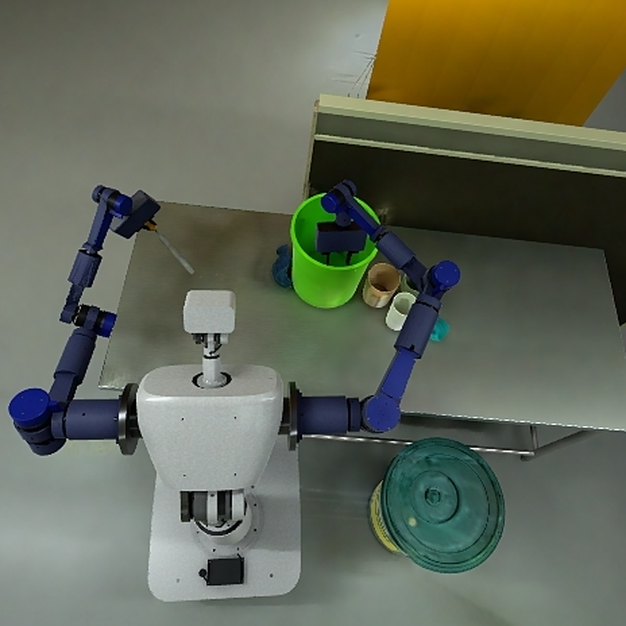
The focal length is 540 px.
### Which one's nearer, the point at [313, 436] or the point at [478, 486]?
a: the point at [478, 486]
b: the point at [313, 436]
a: the point at [478, 486]

### From the camera, how far is the point at [479, 385]?
a: 7.7 meters
b: 0.9 meters
c: 1.9 meters
d: 3.8 meters
c: 1.9 meters

### What's the range from the camera to the tan beaker at [381, 282]?
a: 1.3 meters
b: 0.9 meters
c: 3.0 meters
d: 2.0 meters
d: 2.0 meters

### How far does the point at [425, 262] lie from the point of view of this shot?
a: 0.7 meters
b: 2.1 meters
c: 1.0 meters
d: 1.4 meters
b: 2.1 meters

### How far does the point at [513, 207] lie from the point of view of this shot?
a: 2.0 meters
b: 1.3 meters
c: 2.9 meters
d: 0.9 meters
a: 2.0 meters

### Tell me the distance between the camera and the point at [487, 186].
a: 4.0 meters
b: 0.9 meters
c: 1.9 meters
d: 8.5 meters
c: 1.9 meters

### What's the camera depth reading for the point at [243, 556]?
a: 1.0 meters
b: 2.0 meters
b: 2.0 meters

